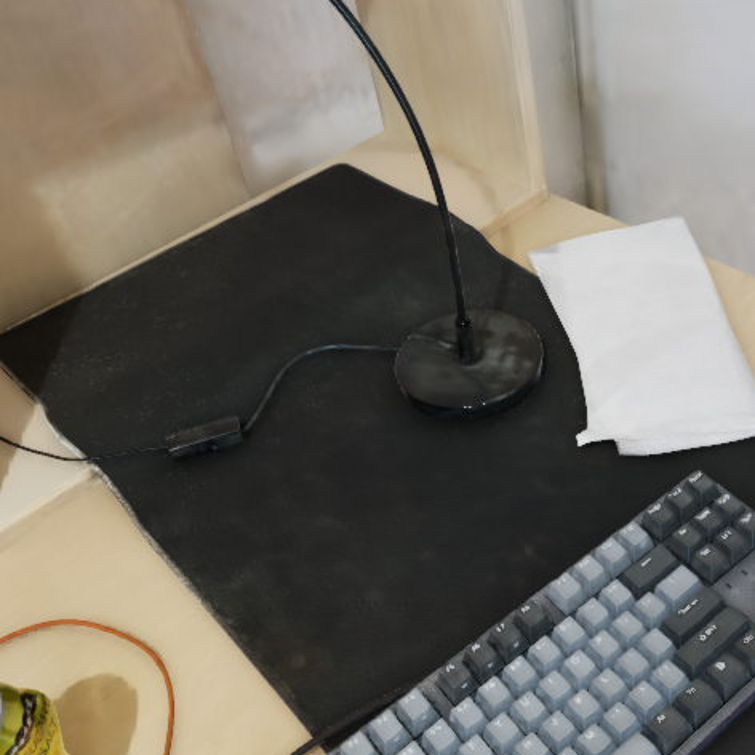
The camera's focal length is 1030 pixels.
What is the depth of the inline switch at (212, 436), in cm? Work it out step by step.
Real span: about 5.5 cm
Edges: (168, 449), (239, 429)
Apparent span = sqrt((239 - 168)^2 + (449 - 429)^2) = 74 px
Depth = focal length * real span / apparent span = 1030 * 5.5 / 74 = 76.6 cm
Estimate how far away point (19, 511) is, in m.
0.77
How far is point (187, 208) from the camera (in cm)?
105.0
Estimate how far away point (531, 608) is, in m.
0.62
